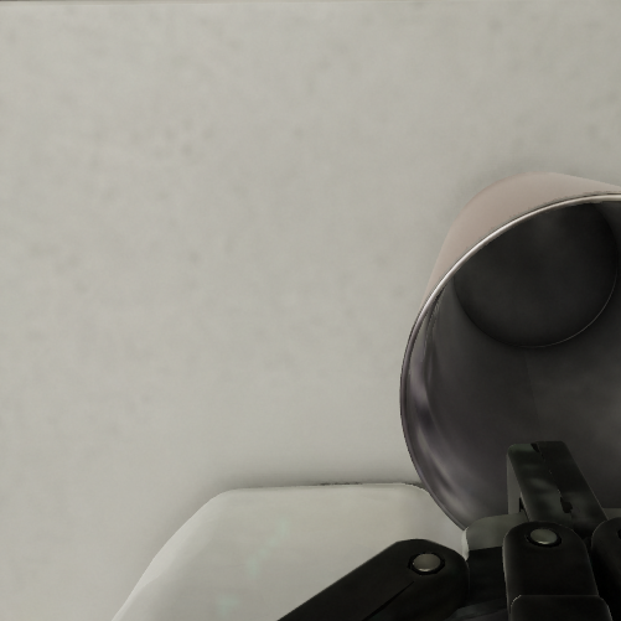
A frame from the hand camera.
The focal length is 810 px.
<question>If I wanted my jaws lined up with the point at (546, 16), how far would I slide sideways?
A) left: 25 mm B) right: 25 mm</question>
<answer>B)</answer>
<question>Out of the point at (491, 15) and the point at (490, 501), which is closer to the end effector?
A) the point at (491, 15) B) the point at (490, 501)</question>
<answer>B)</answer>
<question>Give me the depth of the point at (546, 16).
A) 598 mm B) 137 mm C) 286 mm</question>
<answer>C)</answer>
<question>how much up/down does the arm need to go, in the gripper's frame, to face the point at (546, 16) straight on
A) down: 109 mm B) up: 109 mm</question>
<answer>B)</answer>
